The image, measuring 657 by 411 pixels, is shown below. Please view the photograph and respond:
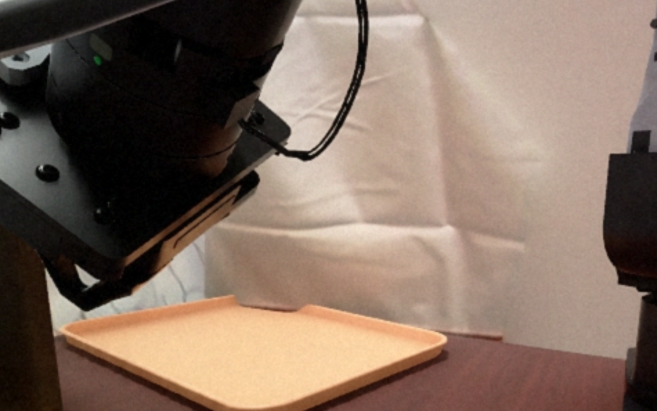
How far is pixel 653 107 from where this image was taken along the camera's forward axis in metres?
0.26

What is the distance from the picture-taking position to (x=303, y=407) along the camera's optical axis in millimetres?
332

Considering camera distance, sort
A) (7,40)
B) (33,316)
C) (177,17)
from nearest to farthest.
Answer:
(7,40), (177,17), (33,316)

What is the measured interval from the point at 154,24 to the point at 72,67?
0.088 feet

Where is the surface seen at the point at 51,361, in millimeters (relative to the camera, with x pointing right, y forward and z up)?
(-148, 315, -90)

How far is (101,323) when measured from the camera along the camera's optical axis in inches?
21.21

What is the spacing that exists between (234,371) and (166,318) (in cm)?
18.9

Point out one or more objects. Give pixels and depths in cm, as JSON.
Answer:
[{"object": "orange tray", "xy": [201, 354], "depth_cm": 45.7}]

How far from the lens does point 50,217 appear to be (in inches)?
6.58

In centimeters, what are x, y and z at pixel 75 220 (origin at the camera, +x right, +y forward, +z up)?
(-6.9, 16.9, -0.7)

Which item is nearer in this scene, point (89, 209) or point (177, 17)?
point (177, 17)

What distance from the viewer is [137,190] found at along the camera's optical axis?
18.6 centimetres

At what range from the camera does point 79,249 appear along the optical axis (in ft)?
0.55

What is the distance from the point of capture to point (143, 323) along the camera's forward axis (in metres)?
0.56

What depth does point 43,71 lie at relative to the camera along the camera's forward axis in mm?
195

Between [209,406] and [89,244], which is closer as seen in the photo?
[89,244]

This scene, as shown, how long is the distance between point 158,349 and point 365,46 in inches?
15.13

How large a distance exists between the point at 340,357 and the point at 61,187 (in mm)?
307
